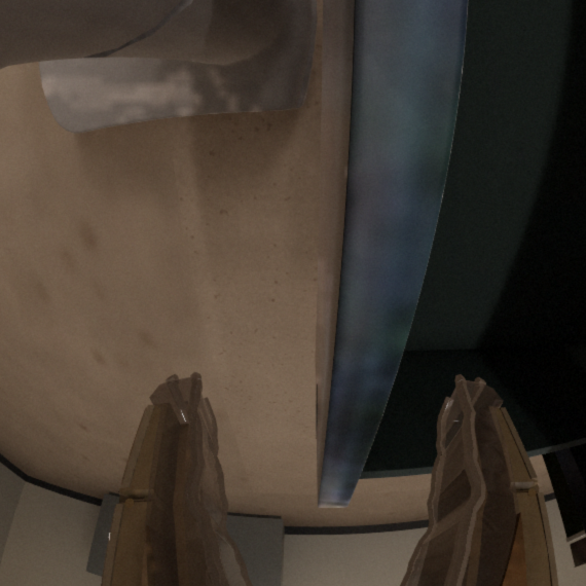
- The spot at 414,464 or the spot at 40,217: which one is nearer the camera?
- The spot at 414,464
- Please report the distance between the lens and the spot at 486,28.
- 4.4 inches
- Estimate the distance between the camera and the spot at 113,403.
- 59.0 inches
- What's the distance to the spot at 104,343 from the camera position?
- 47.6 inches
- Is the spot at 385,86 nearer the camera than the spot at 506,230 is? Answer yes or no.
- Yes
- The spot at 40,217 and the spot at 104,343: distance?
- 22.3 inches
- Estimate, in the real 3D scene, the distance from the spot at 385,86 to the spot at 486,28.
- 5.5 inches
